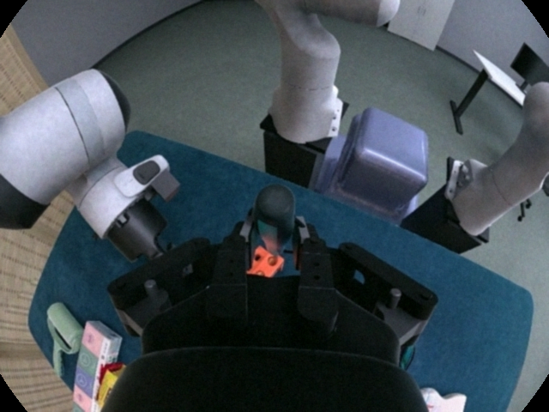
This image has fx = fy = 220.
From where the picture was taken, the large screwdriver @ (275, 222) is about 12.1 cm away.
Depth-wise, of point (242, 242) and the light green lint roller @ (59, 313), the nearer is point (242, 242).
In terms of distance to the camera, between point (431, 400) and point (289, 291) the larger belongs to point (431, 400).
